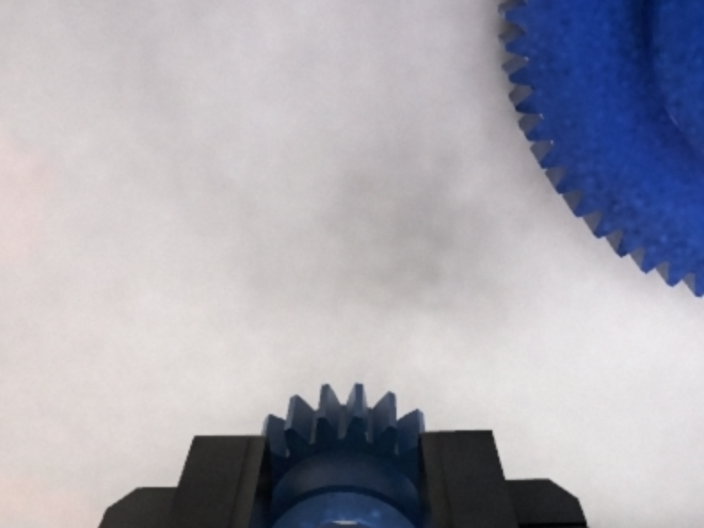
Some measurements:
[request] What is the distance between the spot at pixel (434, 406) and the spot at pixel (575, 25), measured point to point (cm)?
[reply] 4.7 centimeters
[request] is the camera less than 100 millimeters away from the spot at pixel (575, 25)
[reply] no
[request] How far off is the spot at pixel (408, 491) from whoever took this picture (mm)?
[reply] 158 millimeters
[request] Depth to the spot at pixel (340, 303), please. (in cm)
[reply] 19.1 centimeters
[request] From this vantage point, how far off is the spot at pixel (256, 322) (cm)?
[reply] 19.2 centimeters
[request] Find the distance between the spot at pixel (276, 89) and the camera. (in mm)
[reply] 186 millimeters
